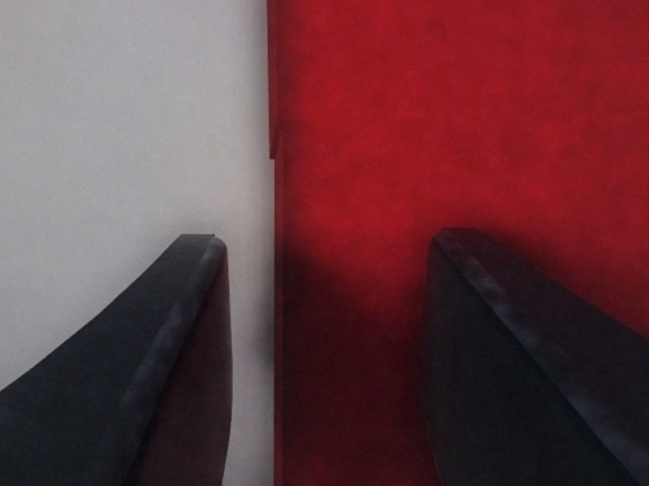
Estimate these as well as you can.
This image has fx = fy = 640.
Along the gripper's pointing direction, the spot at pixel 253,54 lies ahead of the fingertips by 0.026 m.
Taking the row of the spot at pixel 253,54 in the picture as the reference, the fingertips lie below it.
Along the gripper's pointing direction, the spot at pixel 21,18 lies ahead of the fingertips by 0.027 m.
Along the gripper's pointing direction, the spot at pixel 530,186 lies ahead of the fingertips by 0.012 m.
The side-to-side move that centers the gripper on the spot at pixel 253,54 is 0.010 m left.
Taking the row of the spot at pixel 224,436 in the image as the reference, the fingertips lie above it.
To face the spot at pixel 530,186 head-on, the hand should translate 0.028 m right and 0.010 m up.
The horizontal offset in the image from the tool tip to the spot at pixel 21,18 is 0.043 m left.
